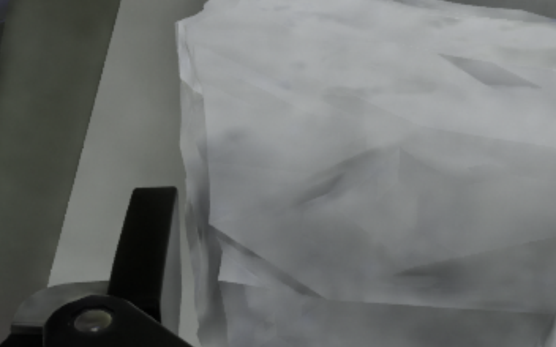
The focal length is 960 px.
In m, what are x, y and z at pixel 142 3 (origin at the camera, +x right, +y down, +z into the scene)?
(-0.027, -0.034, 0.196)

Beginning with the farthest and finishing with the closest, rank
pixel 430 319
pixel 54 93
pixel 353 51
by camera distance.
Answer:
pixel 54 93 → pixel 353 51 → pixel 430 319

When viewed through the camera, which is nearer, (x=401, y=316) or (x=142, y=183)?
(x=401, y=316)

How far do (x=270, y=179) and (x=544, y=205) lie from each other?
41 mm

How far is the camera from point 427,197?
0.466ft

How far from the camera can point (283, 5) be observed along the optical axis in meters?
0.170

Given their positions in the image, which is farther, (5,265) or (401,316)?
(5,265)

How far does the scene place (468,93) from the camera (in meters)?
0.148

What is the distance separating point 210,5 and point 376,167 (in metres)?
0.047

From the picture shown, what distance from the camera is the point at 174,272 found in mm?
147

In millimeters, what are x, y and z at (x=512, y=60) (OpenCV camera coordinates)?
(38, -18, 155)

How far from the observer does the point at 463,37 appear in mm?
161

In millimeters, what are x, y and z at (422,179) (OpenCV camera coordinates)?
(22, 1, 143)

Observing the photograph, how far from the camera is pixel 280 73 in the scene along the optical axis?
0.155 metres

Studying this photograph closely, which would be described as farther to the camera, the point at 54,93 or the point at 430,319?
the point at 54,93

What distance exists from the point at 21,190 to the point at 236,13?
8.4cm

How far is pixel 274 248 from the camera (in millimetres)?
145

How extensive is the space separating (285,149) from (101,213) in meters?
0.088

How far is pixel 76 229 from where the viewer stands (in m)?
0.230

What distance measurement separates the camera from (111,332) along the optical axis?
0.361ft

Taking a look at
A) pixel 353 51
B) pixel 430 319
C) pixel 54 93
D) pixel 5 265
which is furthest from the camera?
pixel 5 265

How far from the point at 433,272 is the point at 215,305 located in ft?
0.112

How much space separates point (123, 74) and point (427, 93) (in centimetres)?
7.9
